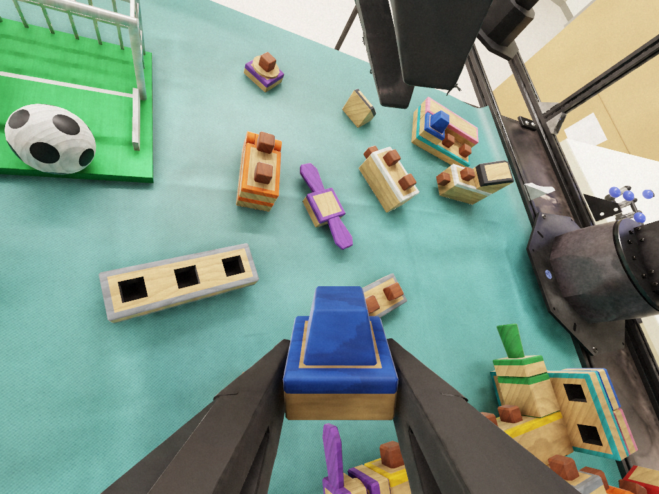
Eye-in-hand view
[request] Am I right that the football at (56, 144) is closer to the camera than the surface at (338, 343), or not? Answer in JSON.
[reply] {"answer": false}
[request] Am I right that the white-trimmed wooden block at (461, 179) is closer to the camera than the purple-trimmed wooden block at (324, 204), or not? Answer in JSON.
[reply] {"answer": false}
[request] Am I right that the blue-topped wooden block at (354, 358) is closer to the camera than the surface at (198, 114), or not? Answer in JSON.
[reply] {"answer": true}
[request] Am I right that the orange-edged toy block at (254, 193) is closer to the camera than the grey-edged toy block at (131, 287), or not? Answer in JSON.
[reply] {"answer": false}
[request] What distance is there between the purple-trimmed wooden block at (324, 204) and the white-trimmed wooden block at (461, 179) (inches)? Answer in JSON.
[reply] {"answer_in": 7.9}
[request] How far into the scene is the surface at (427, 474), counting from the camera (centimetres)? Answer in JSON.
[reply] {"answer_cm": 7.1}
